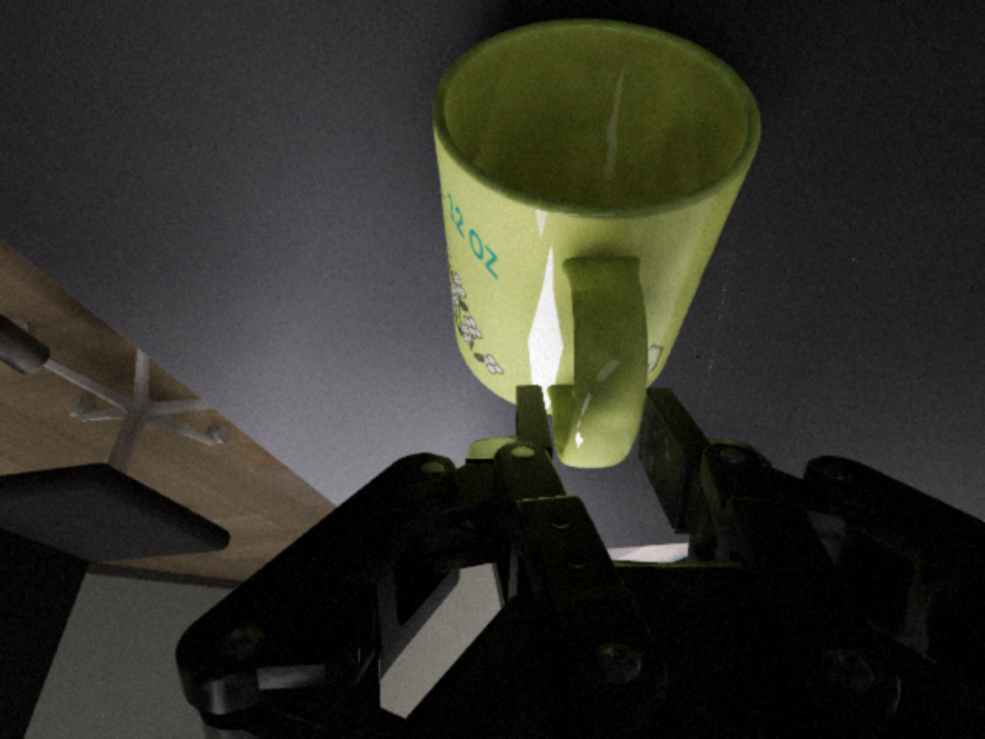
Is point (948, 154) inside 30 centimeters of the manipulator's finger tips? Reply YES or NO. YES
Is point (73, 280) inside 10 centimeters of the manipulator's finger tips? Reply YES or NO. NO
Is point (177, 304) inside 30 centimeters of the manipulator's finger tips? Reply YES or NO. YES
